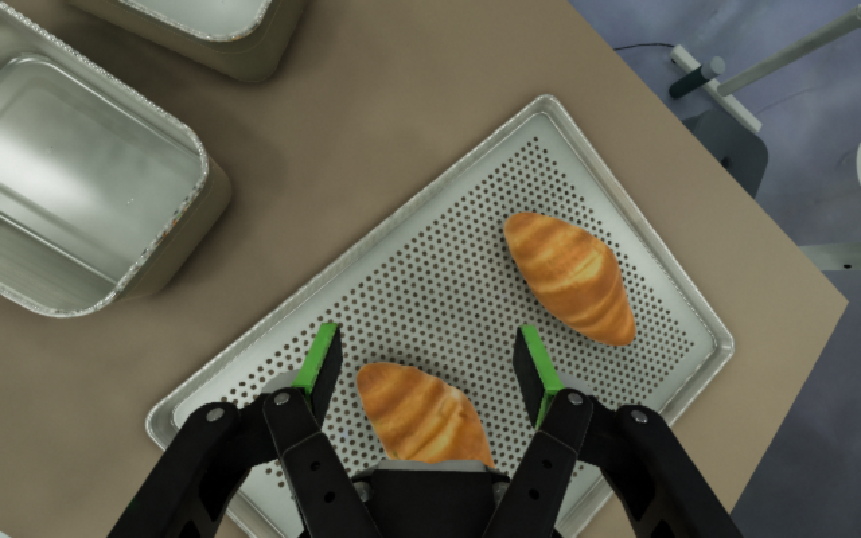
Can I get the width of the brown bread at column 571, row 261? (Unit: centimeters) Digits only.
7.0

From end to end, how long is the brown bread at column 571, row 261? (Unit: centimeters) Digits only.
13.2

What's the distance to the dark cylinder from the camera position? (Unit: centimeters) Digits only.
135.3

